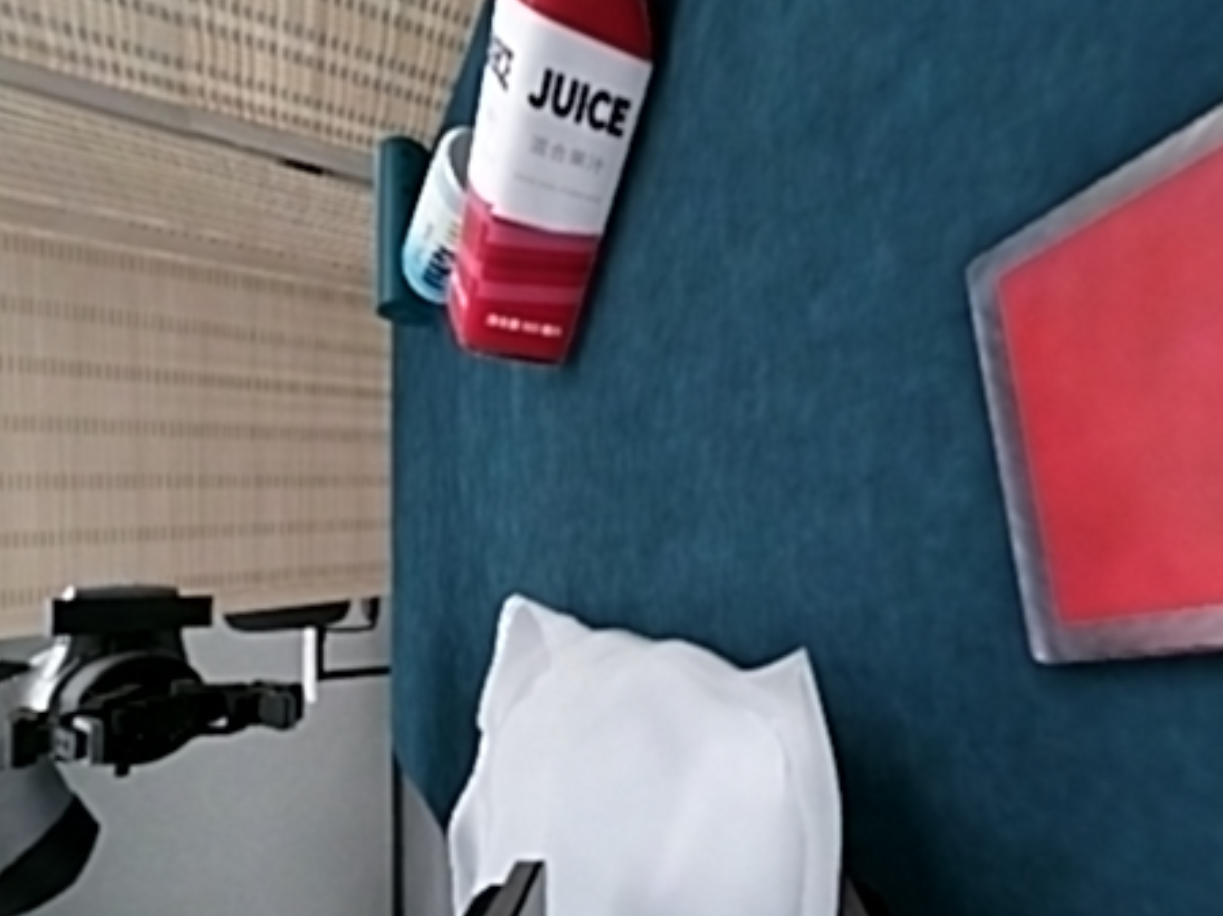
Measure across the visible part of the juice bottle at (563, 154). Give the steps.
True size ≈ 6.9 cm
Edges: (475, 139), (621, 164)
Apparent size = √((621 - 475)² + (164 - 139)²) = 148 px
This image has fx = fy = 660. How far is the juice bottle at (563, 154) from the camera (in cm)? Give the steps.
Depth = focal length · true size / apparent size = 660 · 6.9 / 148 = 30.8 cm
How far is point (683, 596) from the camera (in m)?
0.255
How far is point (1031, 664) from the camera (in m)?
0.136
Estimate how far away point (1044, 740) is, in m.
0.133
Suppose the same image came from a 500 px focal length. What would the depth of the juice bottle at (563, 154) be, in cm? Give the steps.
Depth = focal length · true size / apparent size = 500 · 6.9 / 148 = 23.3 cm
